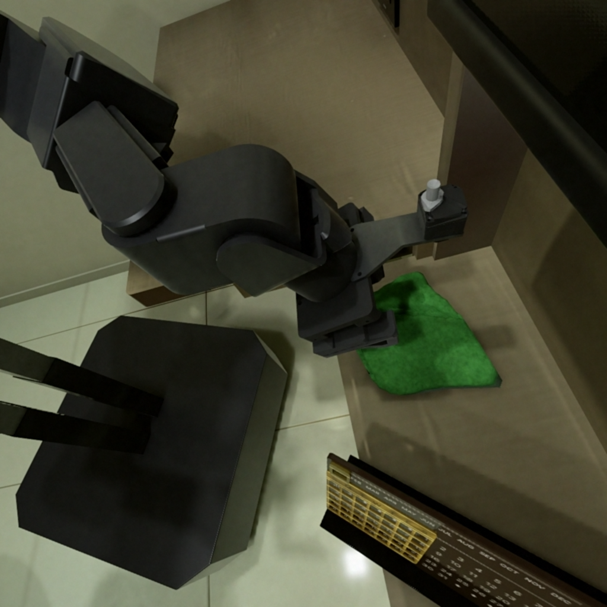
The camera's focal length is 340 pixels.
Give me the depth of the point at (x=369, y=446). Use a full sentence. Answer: Looking through the camera, the point at (x=369, y=446) is about 37.3cm away.
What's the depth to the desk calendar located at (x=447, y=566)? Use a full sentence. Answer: The depth of the desk calendar located at (x=447, y=566) is 26.2cm.
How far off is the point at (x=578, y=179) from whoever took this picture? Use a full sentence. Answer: Looking through the camera, the point at (x=578, y=179) is about 9.8cm away.
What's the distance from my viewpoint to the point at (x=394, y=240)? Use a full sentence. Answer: The camera's distance to the point at (x=394, y=240) comes out to 23.3cm.
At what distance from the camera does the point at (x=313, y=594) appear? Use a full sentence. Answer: Seen from the camera, the point at (x=313, y=594) lies at a depth of 87.4cm.
